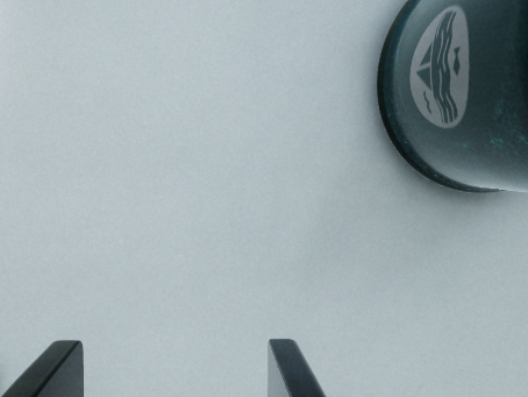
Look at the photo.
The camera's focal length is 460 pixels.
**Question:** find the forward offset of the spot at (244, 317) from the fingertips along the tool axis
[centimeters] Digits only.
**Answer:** 11.1

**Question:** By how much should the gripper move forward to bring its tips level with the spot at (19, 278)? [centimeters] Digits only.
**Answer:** 10.8

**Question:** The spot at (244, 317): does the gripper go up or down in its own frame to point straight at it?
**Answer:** down

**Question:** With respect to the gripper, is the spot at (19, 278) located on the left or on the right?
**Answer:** left

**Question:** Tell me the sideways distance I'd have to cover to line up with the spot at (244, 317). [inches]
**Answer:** right: 1.1

